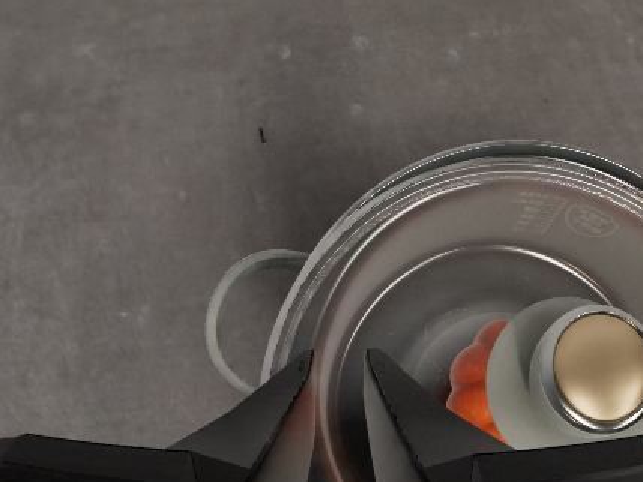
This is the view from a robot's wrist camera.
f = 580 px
[request] How far do you have to raise or lower the gripper, in its own frame, to point straight at pixel [119, 117]?
[a] up by 1 inch [b] down by 1 inch
[reply] [a] up by 1 inch
[request] How much more forward travel do the fingers need to be level with the steamer at [217, 301]?
[a] 5 inches [b] 2 inches [c] 10 inches [d] 22 inches
[reply] [a] 5 inches
[request] Which way to the steamer at [217, 301] from the tool tip, left or right?
[a] right [b] left
[reply] [b] left
[request] How far is pixel [531, 110] from my fingertips?
[a] 9 inches [b] 15 inches [c] 5 inches
[reply] [b] 15 inches
[request] what's the forward distance to pixel [119, 117] from the fingertips along the gripper's axis
[a] 6 inches [b] 13 inches
[reply] [b] 13 inches
